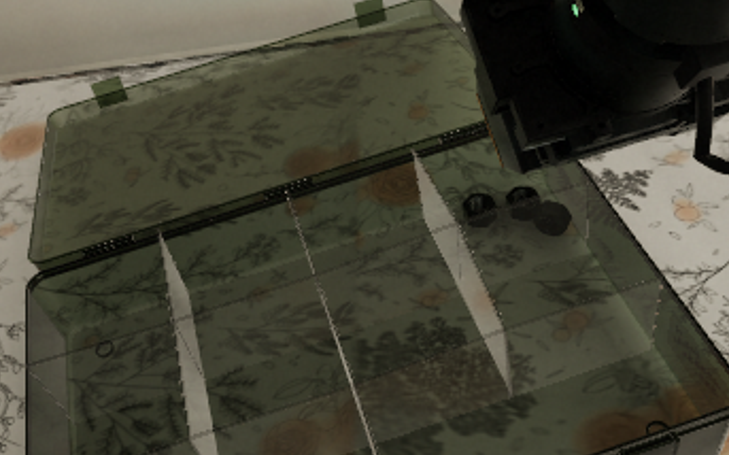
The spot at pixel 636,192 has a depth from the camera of 49.2 cm.
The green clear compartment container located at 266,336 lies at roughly 43.5 cm from the camera.
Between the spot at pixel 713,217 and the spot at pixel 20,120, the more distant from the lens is the spot at pixel 20,120.
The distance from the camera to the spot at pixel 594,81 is 28.3 cm.
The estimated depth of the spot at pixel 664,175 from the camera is 49.7 cm.
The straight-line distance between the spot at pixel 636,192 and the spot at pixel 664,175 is 2.1 cm.
